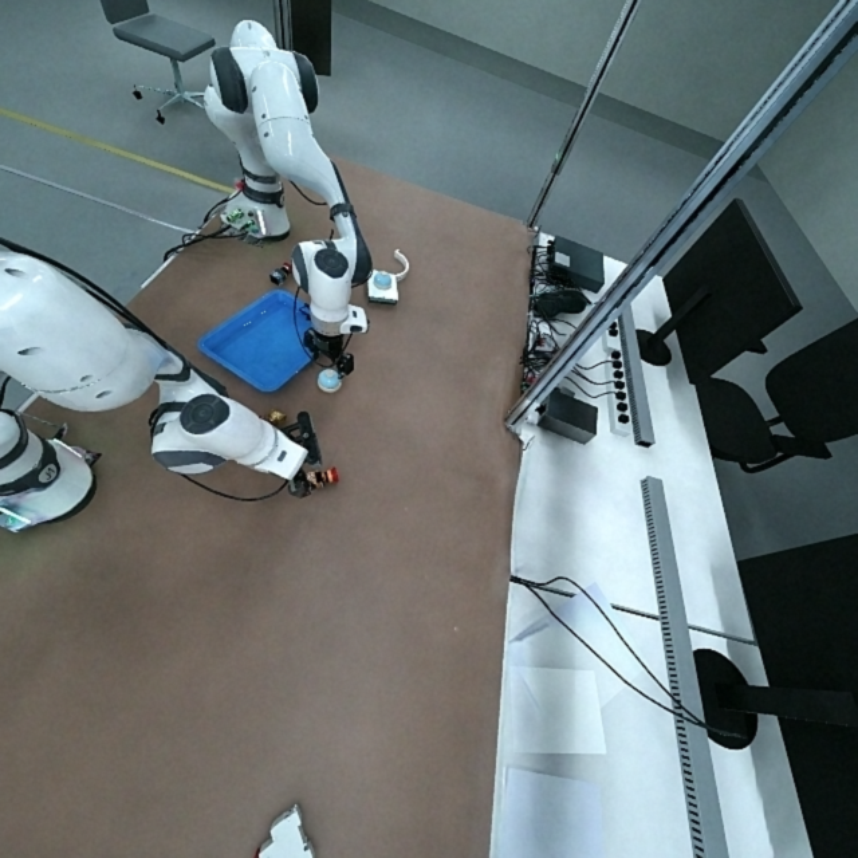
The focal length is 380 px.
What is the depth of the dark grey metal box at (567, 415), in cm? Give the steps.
True size ≈ 13.2 cm
Edges: (560, 435), (575, 398)
Size in the image = √((575 - 560)² + (435 - 398)²) = 40 px
Distance from the camera = focal length × true size / size in the image = 380 × 13.2 / 40 = 125.4 cm
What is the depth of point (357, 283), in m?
0.92
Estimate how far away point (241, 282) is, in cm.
121.7
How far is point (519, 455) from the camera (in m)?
1.11
